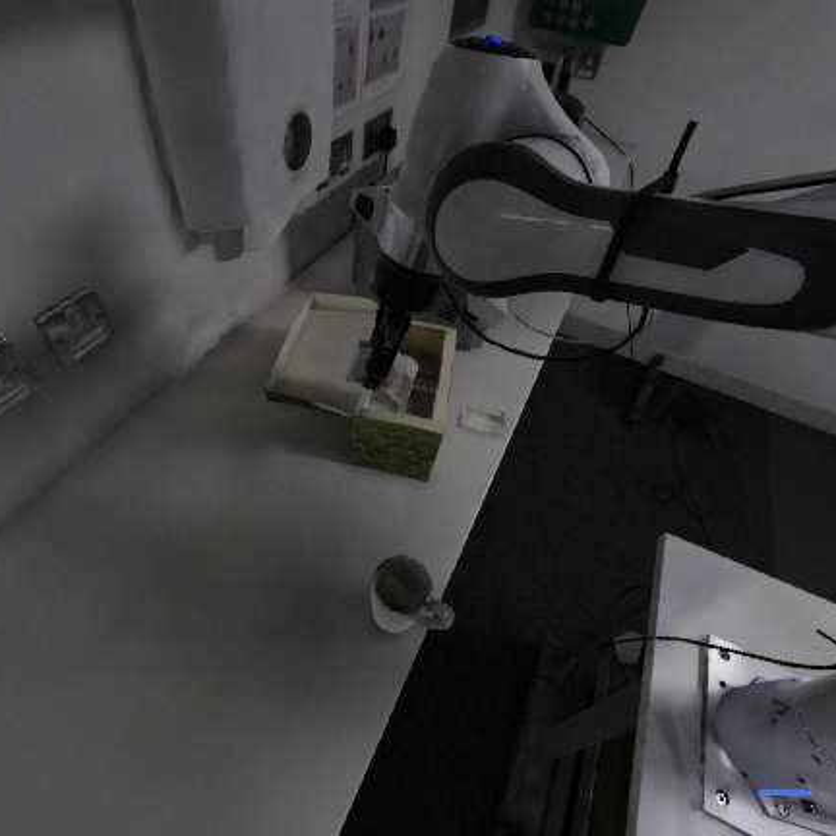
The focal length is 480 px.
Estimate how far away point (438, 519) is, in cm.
73.2
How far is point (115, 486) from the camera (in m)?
0.72
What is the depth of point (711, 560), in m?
0.89
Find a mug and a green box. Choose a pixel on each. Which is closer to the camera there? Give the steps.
Mug: at (403, 573), depth ≈ 60.9 cm
Green box: at (333, 347), depth ≈ 79.0 cm
Compare the depths: 60.9 < 79.0
Closer to the camera: mug
